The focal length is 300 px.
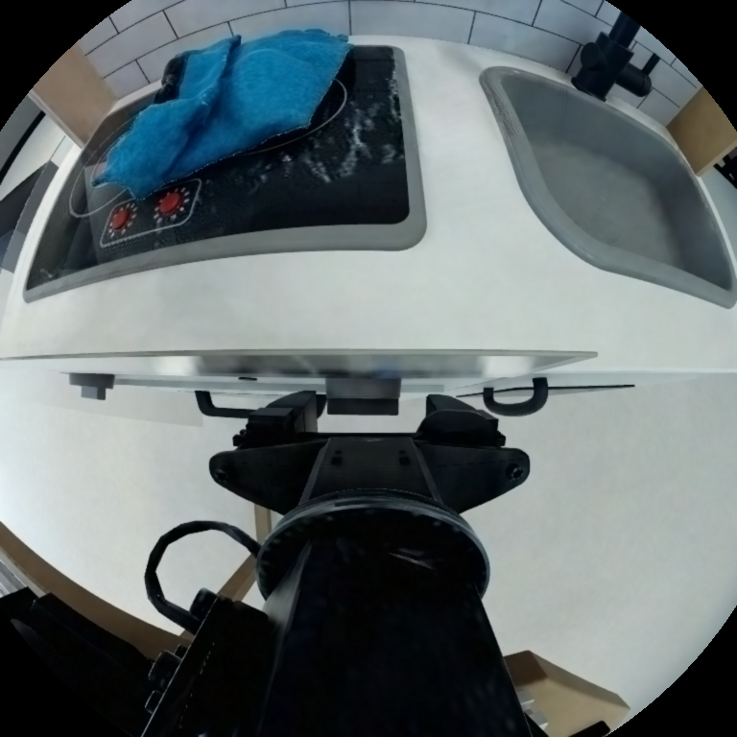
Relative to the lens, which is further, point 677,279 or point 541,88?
point 541,88

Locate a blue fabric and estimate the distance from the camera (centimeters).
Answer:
[238, 101], 8.9 centimeters

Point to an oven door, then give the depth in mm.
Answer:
[205,387], 199 mm

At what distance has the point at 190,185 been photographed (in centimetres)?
11.3

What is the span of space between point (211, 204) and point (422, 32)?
0.234m

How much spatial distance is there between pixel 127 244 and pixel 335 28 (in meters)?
0.236

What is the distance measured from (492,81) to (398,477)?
0.763 feet

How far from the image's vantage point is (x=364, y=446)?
0.078m

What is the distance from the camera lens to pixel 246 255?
111 mm

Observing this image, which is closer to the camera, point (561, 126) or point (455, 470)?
point (455, 470)

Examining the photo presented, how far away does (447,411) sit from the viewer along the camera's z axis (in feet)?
0.295

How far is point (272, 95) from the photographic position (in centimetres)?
9.3

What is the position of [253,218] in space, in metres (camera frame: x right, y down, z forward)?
(-0.048, -0.062, 0.109)

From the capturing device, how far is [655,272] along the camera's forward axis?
0.104 meters

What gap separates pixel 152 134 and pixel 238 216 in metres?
0.062

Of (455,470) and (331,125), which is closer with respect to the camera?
(455,470)

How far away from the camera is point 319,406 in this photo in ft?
0.771

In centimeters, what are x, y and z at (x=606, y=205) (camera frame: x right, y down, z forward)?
(21.1, -14.4, 18.1)

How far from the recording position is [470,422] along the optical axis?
0.090 metres
